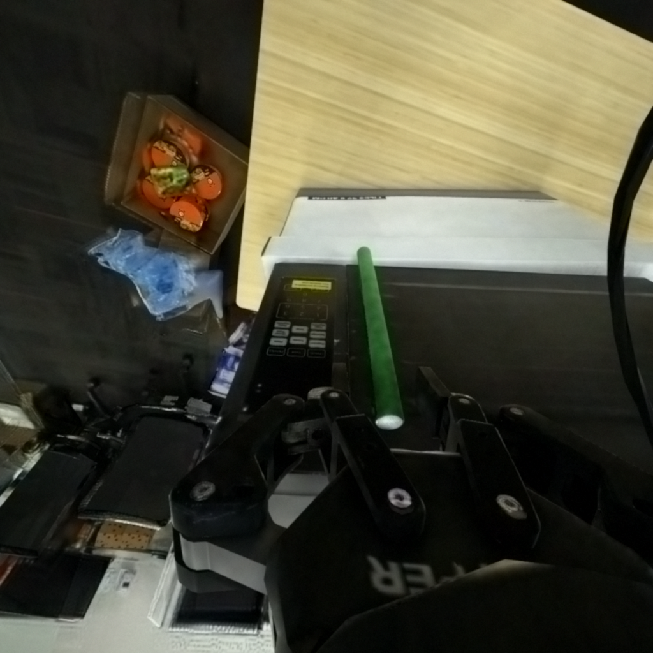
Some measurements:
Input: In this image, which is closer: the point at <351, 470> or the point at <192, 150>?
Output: The point at <351, 470>.
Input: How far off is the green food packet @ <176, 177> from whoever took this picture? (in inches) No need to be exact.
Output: 48 in.
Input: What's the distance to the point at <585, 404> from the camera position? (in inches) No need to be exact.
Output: 7 in.
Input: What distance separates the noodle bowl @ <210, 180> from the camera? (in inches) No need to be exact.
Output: 49 in.
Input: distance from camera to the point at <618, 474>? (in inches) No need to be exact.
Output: 3 in.
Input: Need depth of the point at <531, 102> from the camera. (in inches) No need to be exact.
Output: 19 in.
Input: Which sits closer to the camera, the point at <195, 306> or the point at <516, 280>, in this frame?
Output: The point at <516, 280>.
